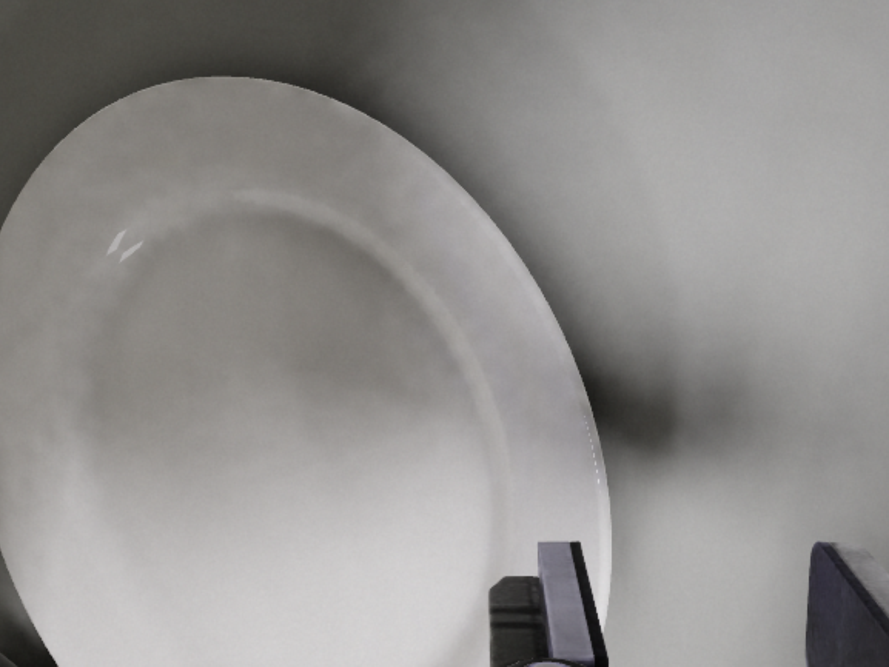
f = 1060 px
Prompt: With 20 cm more along my pointing direction, would I still be short of pixel (x=127, y=626)? True or false?
Response: false

Prompt: hmm, pixel (x=127, y=626)... left of my hand or right?
Response: left

Prompt: What lateral correction lines the TCP up with pixel (x=707, y=486)?
Response: right: 1.4 cm

Prompt: Is the gripper going to be short of pixel (x=650, y=478) even after moving 4 cm in the direction it points? True or false?
Response: true

Prompt: Pixel (x=707, y=486) — how far ahead of the fingertips along the approach axis?
Response: about 5.8 cm

